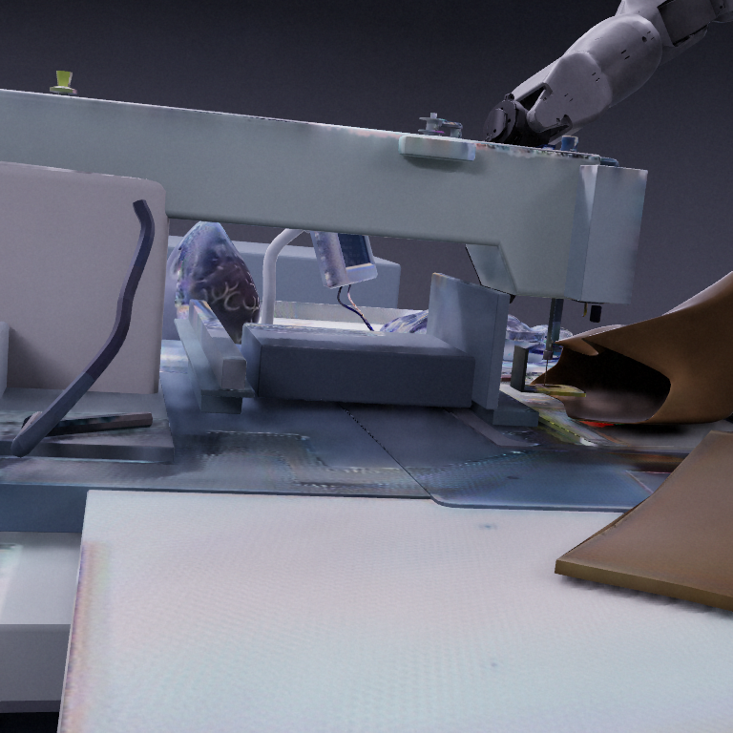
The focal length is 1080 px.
**Depth to the monitor at pixel (336,252), please. Report lengths in inches. Tell me briefly.**
The monitor at pixel (336,252) sits about 55.9 in away.

**Depth to the grey rail at pixel (213,374), please. Report lengths in inches. Tell me briefly.**
The grey rail at pixel (213,374) sits about 36.9 in away.

**Depth to the dark bent rod at pixel (31,432), please. Report lengths in inches. Tell me briefly.**
The dark bent rod at pixel (31,432) sits about 27.3 in away.

**Depth to the surface at (60,221), please. Report lengths in inches. Tell me briefly.**
The surface at (60,221) sits about 35.5 in away.

**Depth to the surface at (189,253), please. Report lengths in inches. Tell me briefly.**
The surface at (189,253) sits about 55.4 in away.

**Depth to the surface at (189,318), please. Report lengths in inches. Tell me briefly.**
The surface at (189,318) sits about 50.2 in away.

**Depth estimate for the surface at (583,450), please. Report lengths in inches. Tell me briefly.**
The surface at (583,450) sits about 36.3 in away.

